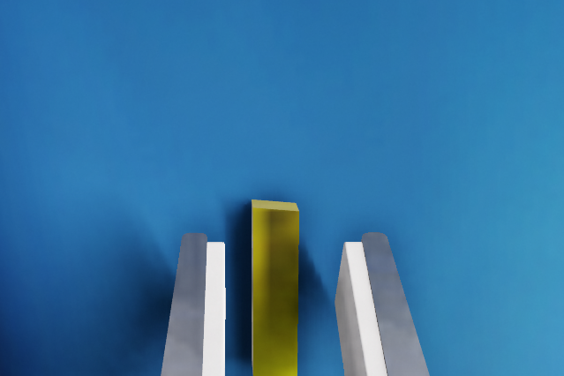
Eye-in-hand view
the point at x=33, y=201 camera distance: 13.5 cm
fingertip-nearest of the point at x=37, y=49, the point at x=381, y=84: the point at x=381, y=84
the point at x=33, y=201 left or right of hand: left
